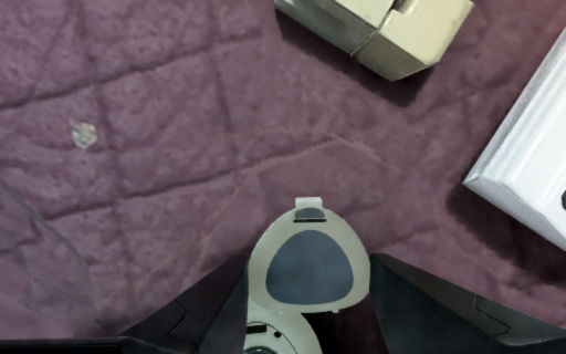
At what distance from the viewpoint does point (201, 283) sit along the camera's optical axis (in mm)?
82

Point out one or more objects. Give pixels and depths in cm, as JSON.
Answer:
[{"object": "white rounded casing", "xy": [331, 270], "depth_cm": 10.6}]

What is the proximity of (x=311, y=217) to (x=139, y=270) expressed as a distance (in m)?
0.10

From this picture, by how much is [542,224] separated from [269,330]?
110 millimetres

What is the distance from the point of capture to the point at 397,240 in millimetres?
166

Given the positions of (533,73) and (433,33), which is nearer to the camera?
(433,33)

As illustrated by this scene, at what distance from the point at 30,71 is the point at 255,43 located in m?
0.10

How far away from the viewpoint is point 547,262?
6.43 inches

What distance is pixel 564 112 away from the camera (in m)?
0.12

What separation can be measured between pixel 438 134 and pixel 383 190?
35mm

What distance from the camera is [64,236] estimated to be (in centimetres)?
16.4

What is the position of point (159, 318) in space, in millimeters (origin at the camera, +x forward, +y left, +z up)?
(65, 21, -25)

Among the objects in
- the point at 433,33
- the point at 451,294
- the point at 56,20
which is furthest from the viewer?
the point at 56,20

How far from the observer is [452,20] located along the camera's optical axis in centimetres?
13.3

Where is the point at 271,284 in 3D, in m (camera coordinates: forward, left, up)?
(0.106, 0.003, -0.031)

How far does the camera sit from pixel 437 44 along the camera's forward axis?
13.3cm

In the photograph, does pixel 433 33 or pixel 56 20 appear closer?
pixel 433 33

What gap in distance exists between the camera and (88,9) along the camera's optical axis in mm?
159
